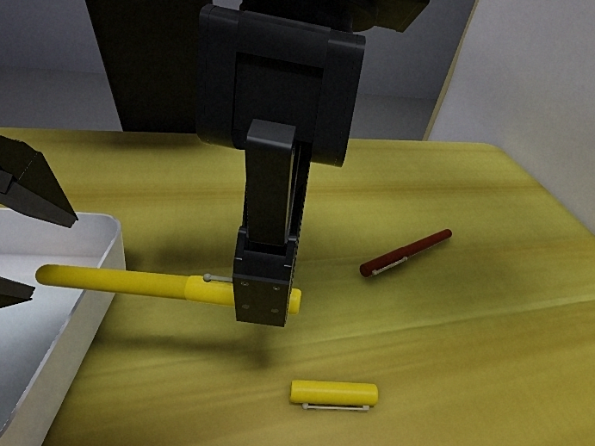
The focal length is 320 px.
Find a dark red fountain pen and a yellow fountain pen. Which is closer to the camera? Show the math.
Dark red fountain pen: at (419, 248), depth ≈ 35.2 cm
Yellow fountain pen: at (175, 288), depth ≈ 17.0 cm
Comparison: 17.0 < 35.2
Answer: yellow fountain pen
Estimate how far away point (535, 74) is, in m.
0.544
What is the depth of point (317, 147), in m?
0.112
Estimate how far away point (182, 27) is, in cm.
42.0
